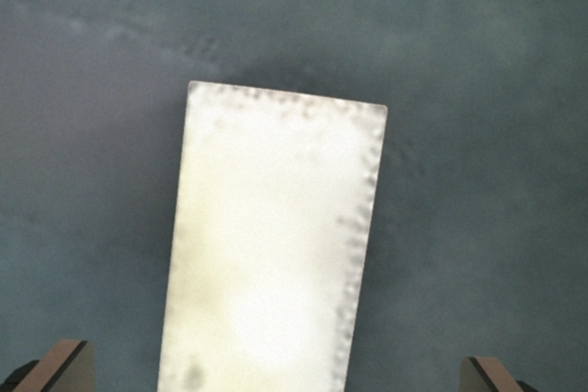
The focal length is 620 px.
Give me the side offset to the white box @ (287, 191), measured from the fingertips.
3 millimeters to the right
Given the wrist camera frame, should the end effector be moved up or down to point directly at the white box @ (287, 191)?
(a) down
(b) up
(b) up
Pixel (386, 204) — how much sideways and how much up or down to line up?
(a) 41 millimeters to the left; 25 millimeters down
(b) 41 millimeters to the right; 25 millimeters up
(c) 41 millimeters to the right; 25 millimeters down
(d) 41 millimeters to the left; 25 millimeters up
(b) 41 millimeters to the right; 25 millimeters up
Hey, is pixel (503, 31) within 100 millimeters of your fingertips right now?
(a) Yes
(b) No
(b) No
